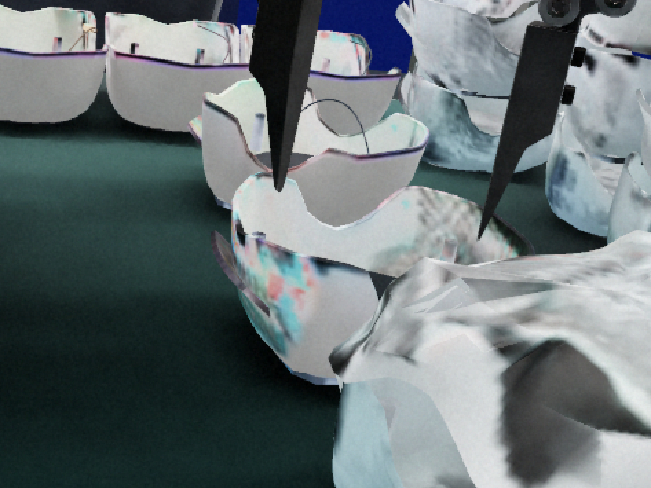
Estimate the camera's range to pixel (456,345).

~18.6cm

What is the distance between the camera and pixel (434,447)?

~25.0cm

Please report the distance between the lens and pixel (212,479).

~23.7cm

